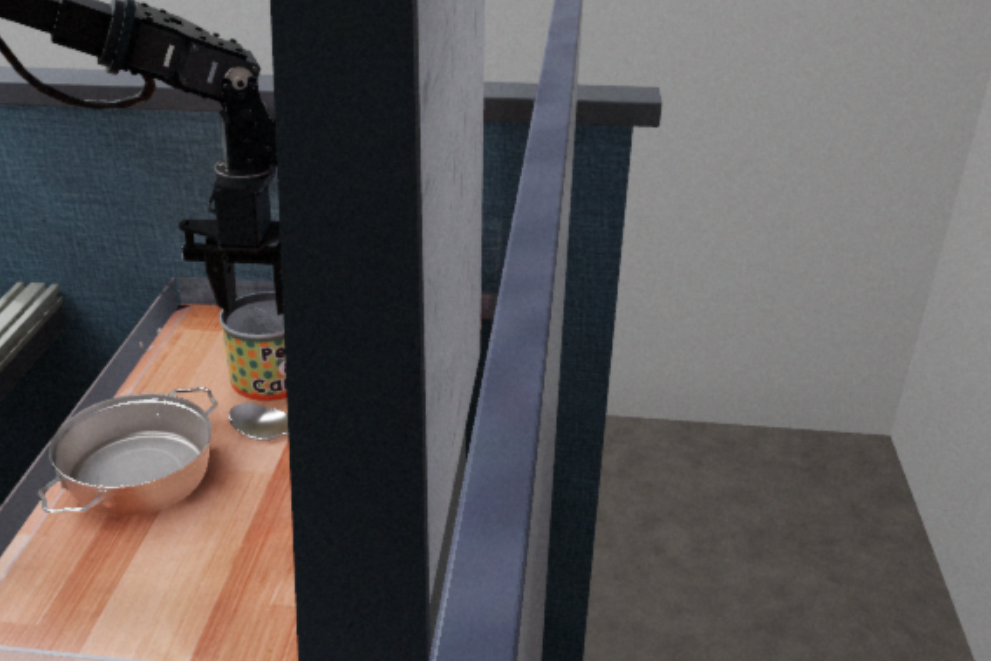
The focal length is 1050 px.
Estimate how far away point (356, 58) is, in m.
0.370
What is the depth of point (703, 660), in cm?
173.3
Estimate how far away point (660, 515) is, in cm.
203.8
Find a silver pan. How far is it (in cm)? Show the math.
Position in the image: (102, 440)
Edge pixels: (52, 464), (210, 446)
Size in pixels = √((210 - 52)² + (464 - 446)²) = 159 px
Physical size ≈ 10.6 cm
Depth = focal length · physical size / size in pixels = 1050 · 10.6 / 159 = 70.0 cm
